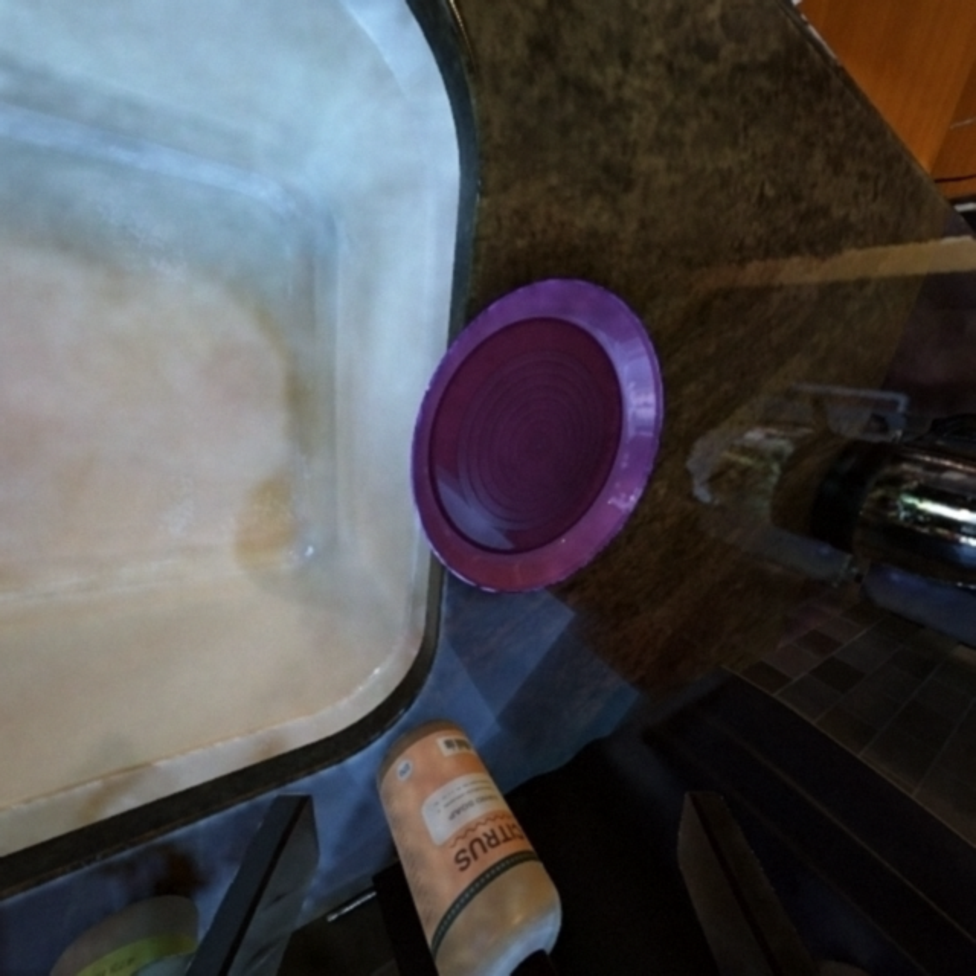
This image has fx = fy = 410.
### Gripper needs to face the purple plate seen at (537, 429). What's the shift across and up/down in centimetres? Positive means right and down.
+3, -7

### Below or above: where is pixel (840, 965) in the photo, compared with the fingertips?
below

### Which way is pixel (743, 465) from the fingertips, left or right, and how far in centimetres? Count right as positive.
+26

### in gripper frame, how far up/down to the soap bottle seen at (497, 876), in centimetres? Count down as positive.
+14

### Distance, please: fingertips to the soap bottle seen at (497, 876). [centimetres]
15

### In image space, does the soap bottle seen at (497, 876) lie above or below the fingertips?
below

